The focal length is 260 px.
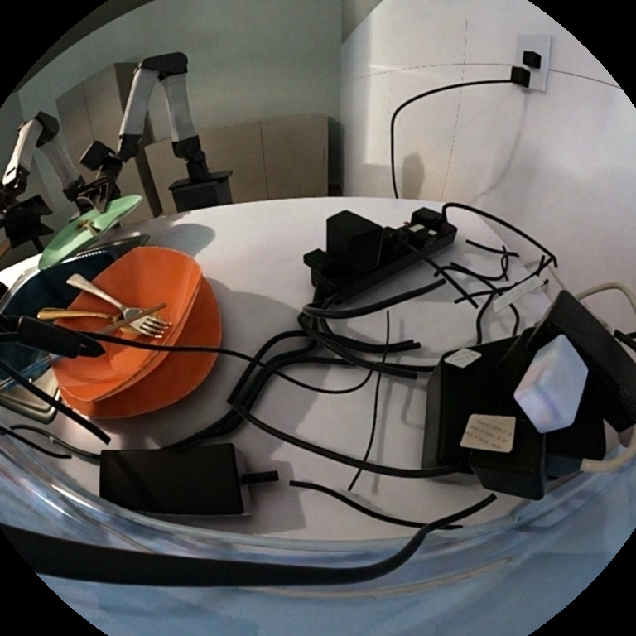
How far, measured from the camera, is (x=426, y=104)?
595 mm

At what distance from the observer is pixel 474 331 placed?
276 mm

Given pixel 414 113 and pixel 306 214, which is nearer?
pixel 306 214

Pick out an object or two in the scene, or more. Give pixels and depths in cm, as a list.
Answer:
- green plate [65, 245]: 31.8 cm
- black power adapter [211, 489]: 14.9 cm
- black power strip [380, 258]: 31.5 cm

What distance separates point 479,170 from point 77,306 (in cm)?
76.9

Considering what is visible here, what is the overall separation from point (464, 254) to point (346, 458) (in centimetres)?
37.4

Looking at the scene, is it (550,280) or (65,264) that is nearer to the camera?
(550,280)

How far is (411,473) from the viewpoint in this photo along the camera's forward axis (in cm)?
13.7

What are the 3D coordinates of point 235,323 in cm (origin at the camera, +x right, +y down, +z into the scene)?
(-9.4, 0.6, 29.0)

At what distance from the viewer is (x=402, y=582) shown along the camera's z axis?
0.328 feet

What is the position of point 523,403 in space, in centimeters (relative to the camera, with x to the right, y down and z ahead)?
(10.3, 4.3, 9.8)

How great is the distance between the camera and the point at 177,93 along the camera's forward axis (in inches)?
16.98

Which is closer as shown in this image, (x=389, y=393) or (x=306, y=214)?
(x=389, y=393)

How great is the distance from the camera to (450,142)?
0.534 meters

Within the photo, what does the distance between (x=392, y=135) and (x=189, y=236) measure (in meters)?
0.421

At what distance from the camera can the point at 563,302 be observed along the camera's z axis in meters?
0.124

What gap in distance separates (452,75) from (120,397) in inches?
36.60

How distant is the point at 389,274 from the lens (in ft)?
1.078
